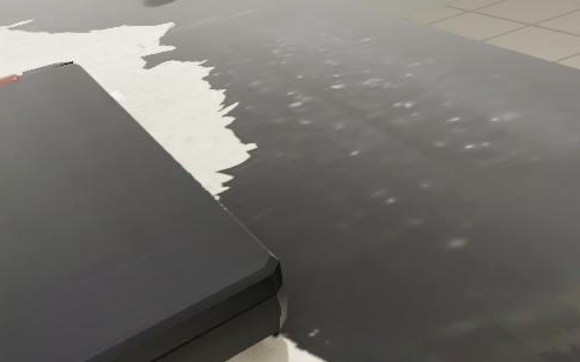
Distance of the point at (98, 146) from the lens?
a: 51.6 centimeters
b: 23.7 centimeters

b

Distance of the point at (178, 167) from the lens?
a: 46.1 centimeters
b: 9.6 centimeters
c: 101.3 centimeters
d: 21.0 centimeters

d

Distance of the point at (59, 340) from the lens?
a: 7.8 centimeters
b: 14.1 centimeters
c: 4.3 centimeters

b

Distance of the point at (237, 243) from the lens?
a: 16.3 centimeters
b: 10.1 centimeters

a

